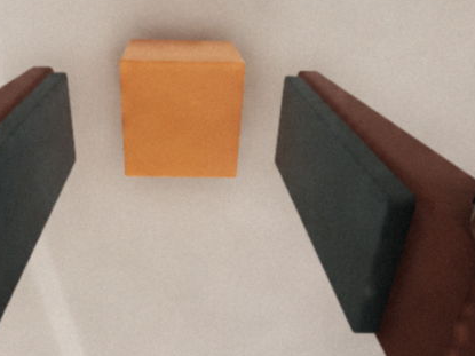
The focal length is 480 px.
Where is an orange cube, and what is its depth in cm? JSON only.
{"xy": [185, 121], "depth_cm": 11.2}
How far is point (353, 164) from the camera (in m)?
0.062
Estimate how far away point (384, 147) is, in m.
0.063
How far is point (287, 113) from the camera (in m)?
0.098
